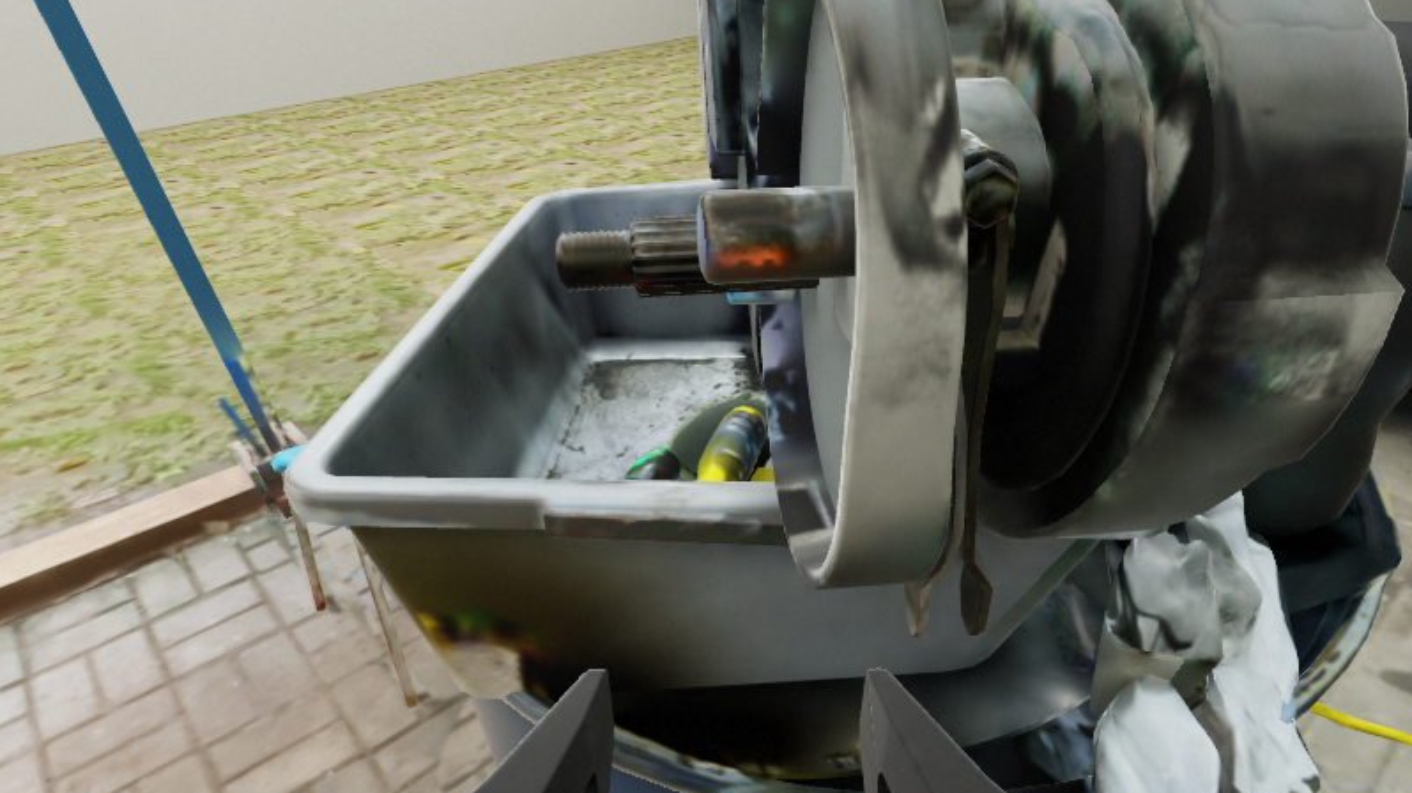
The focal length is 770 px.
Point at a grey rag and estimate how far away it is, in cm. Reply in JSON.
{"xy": [1181, 597], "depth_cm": 28.9}
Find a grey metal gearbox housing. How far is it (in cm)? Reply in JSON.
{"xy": [1101, 225], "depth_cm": 13.1}
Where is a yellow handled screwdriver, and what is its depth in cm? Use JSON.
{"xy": [740, 446], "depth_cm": 42.7}
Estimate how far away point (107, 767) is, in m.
1.303
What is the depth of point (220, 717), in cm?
137.8
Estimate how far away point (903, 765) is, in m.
0.091
